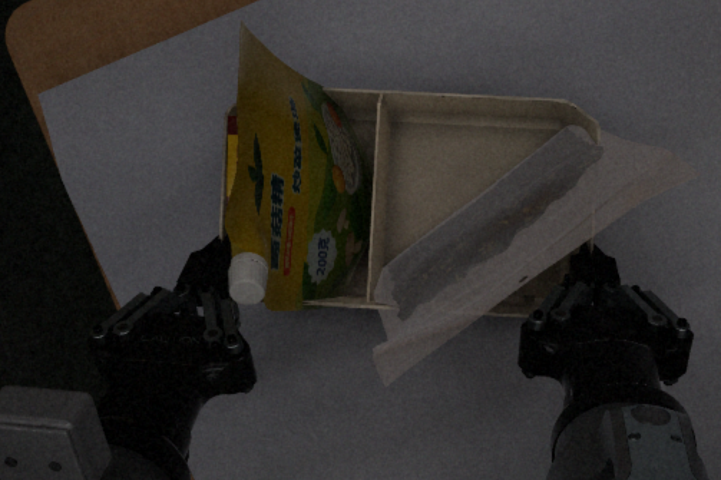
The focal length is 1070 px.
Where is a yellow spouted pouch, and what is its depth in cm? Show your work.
Location: (326, 234)
Opposite edges: (291, 310), (309, 78)
Size in the image = sqrt((309 - 291)^2 + (310 - 78)^2) = 233 px
Physical size ≈ 14.9 cm
Depth = focal length * physical size / size in the image = 1070 * 14.9 / 233 = 68.4 cm
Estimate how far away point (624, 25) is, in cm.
73.6
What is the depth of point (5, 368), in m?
1.397
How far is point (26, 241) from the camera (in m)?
1.385
